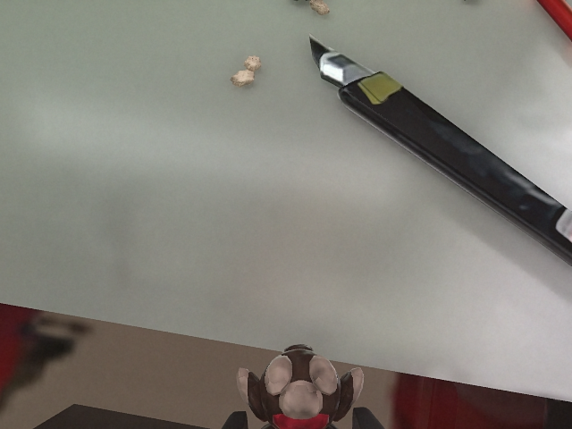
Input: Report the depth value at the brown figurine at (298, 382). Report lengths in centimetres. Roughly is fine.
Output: About 9 centimetres
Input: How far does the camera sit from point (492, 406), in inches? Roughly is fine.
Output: About 23 inches
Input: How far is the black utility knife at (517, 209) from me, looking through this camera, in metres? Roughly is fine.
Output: About 0.17 metres
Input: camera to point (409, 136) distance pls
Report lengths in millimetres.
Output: About 177 millimetres
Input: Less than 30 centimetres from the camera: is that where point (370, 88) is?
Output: Yes
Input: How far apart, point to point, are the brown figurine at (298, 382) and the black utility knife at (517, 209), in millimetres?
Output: About 120 millimetres
